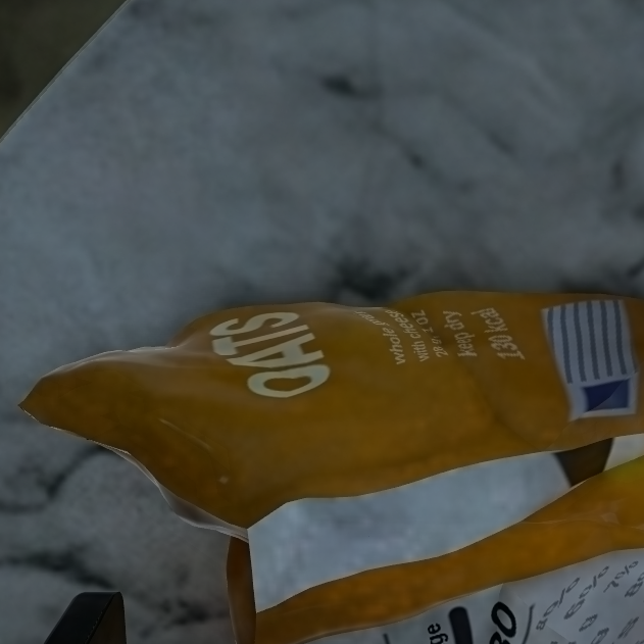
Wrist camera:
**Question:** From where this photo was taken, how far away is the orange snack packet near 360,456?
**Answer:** 9.8 centimeters or so.

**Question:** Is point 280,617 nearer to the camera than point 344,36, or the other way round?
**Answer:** That would be point 280,617.

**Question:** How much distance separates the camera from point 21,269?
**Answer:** The depth is 16.0 centimeters.

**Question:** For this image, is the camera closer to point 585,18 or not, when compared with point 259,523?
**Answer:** no

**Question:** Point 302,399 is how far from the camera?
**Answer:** 10.5 centimeters.

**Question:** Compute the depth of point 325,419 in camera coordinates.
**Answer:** Point 325,419 sits about 10.1 centimeters away.

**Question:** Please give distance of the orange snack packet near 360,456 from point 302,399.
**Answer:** Straight line: 1.2 centimeters.

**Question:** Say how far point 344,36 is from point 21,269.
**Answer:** About 8.3 centimeters, straight-line.

